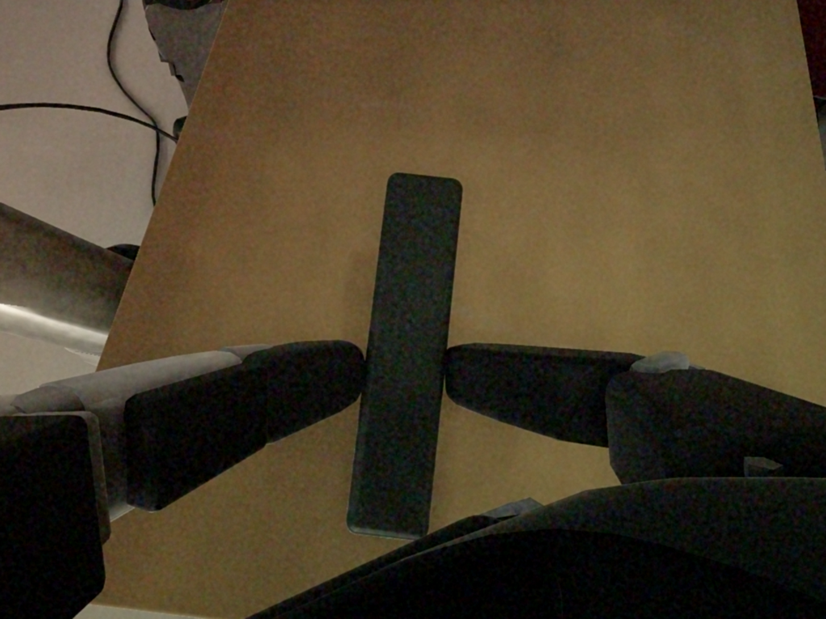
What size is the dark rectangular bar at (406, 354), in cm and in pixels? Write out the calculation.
Real size ≈ 8.7 cm
Edges: (386, 537), (426, 175)
Size in pixels = sqrt((426 - 386)^2 + (537 - 175)^2) = 364 px
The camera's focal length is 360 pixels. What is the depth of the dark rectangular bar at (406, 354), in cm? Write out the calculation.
Distance = focal length * real size / size in pixels = 360 * 8.7 / 364 = 8.6 cm
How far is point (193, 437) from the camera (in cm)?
5.2
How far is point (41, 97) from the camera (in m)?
0.689
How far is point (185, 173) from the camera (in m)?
0.164
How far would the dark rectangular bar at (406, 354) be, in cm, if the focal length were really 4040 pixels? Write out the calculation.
Distance = focal length * real size / size in pixels = 4040 * 8.7 / 364 = 96.6 cm
